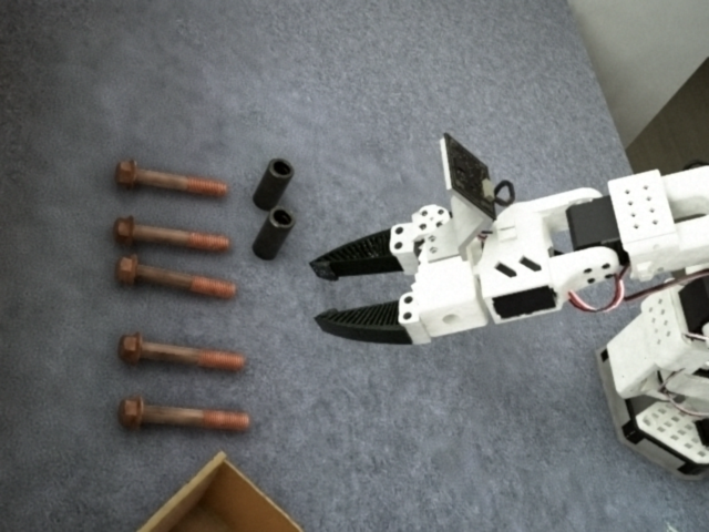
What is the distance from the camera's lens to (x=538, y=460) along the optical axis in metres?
0.661

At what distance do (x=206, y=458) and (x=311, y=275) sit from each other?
158mm

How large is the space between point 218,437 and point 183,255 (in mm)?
127

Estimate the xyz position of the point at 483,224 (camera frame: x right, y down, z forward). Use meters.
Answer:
(0.068, -0.022, 0.539)

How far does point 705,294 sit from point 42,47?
18.41 inches

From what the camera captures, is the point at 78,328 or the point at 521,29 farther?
the point at 521,29

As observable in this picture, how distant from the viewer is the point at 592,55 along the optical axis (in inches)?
43.28

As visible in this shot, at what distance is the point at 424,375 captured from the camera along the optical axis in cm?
66.5

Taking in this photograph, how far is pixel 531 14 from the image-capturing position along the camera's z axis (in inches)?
38.31

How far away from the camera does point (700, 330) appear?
628mm

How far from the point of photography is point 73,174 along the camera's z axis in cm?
64.7

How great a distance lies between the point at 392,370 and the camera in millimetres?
657

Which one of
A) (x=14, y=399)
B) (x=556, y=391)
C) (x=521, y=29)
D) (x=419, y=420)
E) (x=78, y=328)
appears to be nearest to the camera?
(x=14, y=399)

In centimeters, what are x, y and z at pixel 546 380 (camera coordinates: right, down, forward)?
(13.3, 7.9, 70.5)

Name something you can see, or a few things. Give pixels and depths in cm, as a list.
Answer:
- copper bolt (147, 413): 55.5 cm
- dark sleeve (278, 226): 64.0 cm

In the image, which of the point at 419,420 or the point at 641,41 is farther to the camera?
the point at 641,41

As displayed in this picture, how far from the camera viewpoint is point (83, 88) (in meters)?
0.693

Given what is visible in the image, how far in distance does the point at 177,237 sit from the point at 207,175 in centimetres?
7.2
